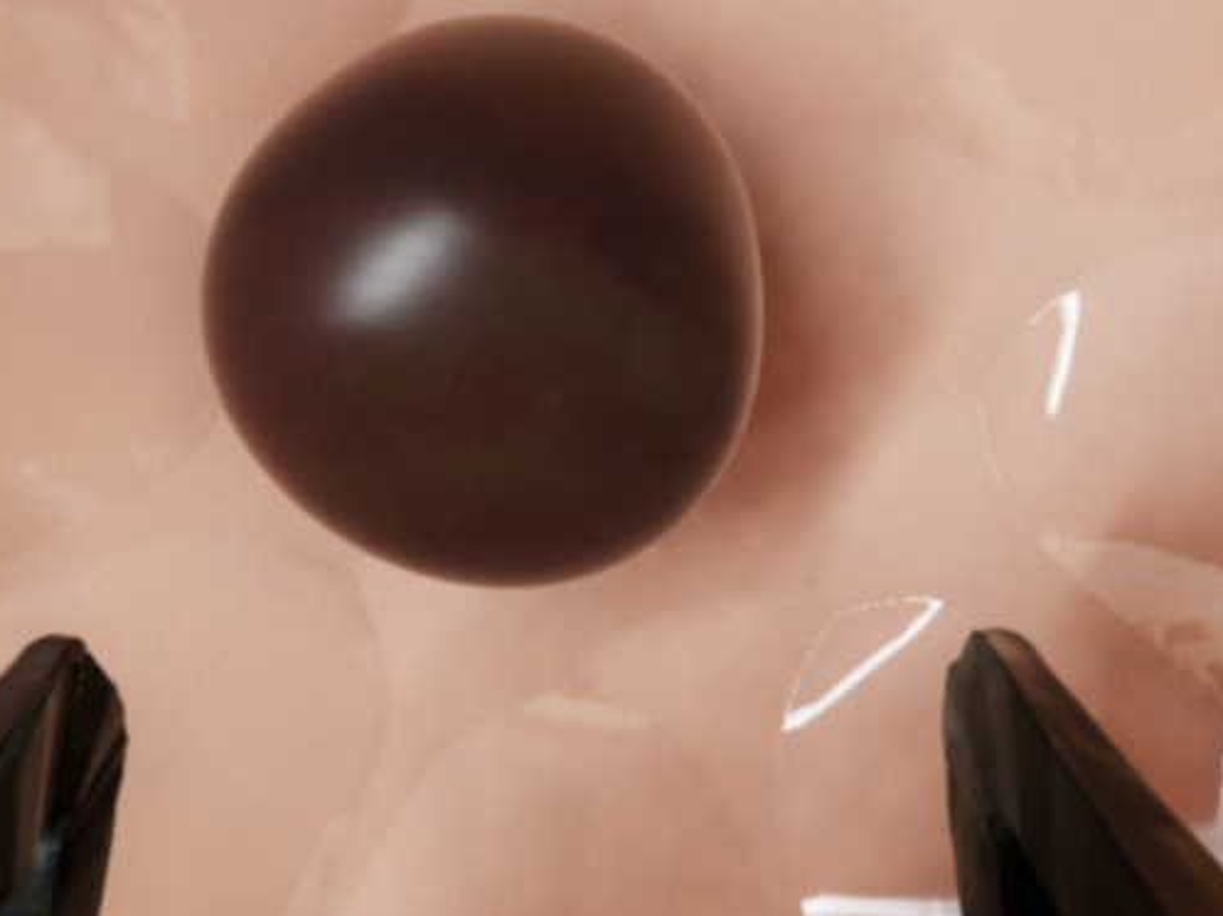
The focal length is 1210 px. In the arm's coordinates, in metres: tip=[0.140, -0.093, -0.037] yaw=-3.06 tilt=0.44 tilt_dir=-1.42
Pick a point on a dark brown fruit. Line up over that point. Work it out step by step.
Dark brown fruit: pixel (449, 235)
Going straight down, the gripper lands at: (542, 583)
Gap right in the picture ≈ -0.007 m
Gap up in the picture ≈ 0.039 m
Picture right, in the arm's axes = (cos(yaw), sin(yaw)) = (cos(-3.06), sin(-3.06)) = (-0.997, -0.082)
Picture up, in the arm's axes = (-sin(yaw), cos(yaw)) = (0.082, -0.997)
Move = gap right × picture right + gap up × picture up = -0.007 × (-0.997, -0.082) + 0.039 × (0.082, -0.997) = (0.010, -0.038) m
Goal = tip + move = (0.140, -0.093) + (0.010, -0.038) = (0.150, -0.131) m
Length of the move = √(0.010² + (-0.038)²) = 0.039 m
Lined up before the move (within 0.02 m)? 0.039 ≥ 0.02, so no
